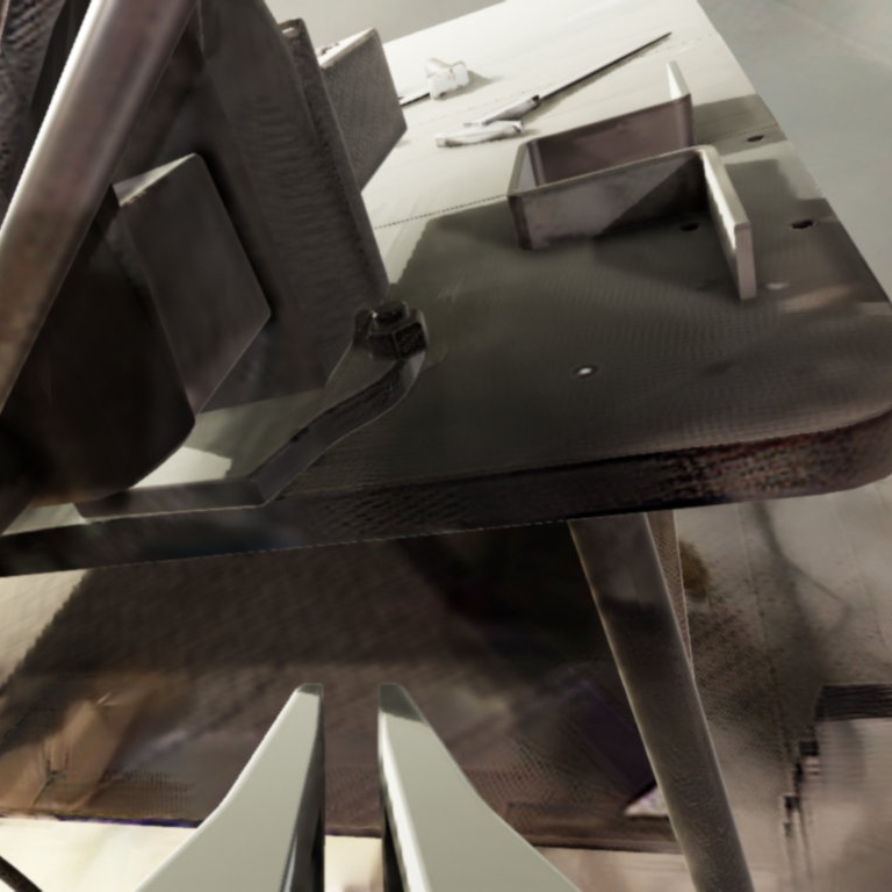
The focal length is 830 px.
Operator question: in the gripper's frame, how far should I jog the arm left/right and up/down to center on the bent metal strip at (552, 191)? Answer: Right 8.3 cm and up 3.6 cm.
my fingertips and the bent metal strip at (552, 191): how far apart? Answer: 27.5 cm.
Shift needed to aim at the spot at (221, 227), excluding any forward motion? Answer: Left 3.6 cm and up 3.9 cm.
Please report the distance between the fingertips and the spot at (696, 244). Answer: 25.5 cm.
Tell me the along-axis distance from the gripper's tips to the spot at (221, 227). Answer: 15.7 cm.
